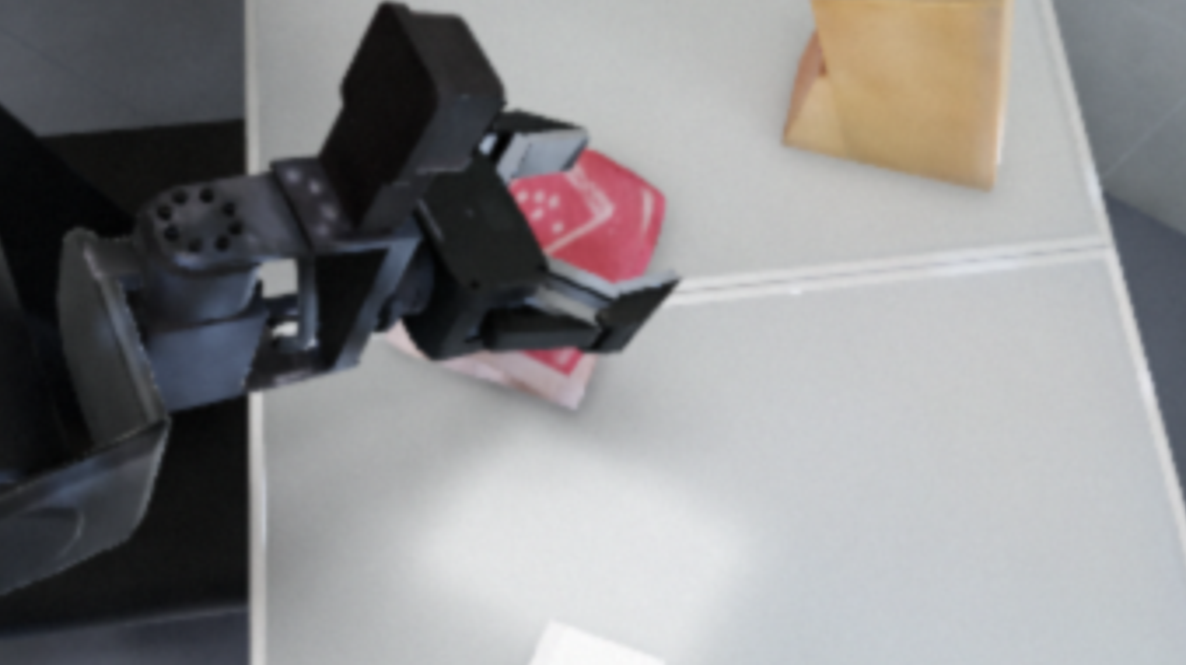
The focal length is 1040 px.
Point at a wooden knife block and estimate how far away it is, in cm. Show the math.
Position in the image: (879, 29)
Endpoints: (811, 7), (1010, 46)
Apparent size = sqrt((1010 - 811)^2 + (46 - 7)^2) = 203 px
Physical size ≈ 11.3 cm
Depth = focal length * physical size / apparent size = 1040 * 11.3 / 203 = 57.9 cm
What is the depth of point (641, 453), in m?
0.688
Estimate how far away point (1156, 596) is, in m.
0.679
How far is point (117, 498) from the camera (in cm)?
33.3
